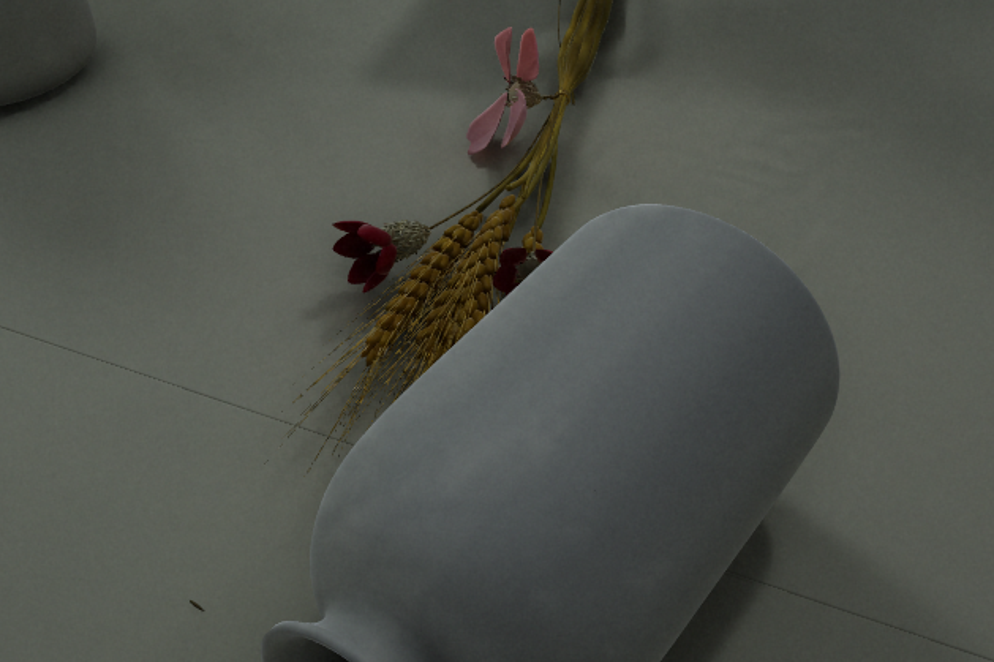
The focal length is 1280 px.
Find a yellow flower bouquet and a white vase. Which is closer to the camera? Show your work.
Yellow flower bouquet: at (478, 269), depth ~ 36.7 cm
White vase: at (669, 359), depth ~ 26.4 cm
Comparison: 26.4 < 36.7
Answer: white vase
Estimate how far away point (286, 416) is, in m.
0.36
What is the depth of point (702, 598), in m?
0.26
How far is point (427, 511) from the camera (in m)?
0.24
